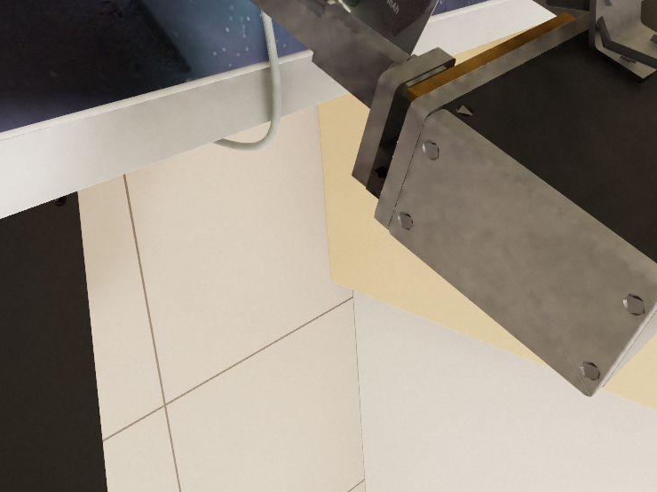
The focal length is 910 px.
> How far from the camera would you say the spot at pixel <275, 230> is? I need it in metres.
~1.6 m.
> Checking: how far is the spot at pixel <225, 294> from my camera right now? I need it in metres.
~1.5 m.
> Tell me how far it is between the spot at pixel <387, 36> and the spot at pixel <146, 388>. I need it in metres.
~1.1 m.
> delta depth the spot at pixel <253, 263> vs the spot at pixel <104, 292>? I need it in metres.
~0.2 m.
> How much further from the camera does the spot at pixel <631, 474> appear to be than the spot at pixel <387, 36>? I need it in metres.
~1.0 m.
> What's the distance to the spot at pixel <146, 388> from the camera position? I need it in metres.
~1.4 m.
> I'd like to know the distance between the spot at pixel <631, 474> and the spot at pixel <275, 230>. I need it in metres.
~0.7 m.
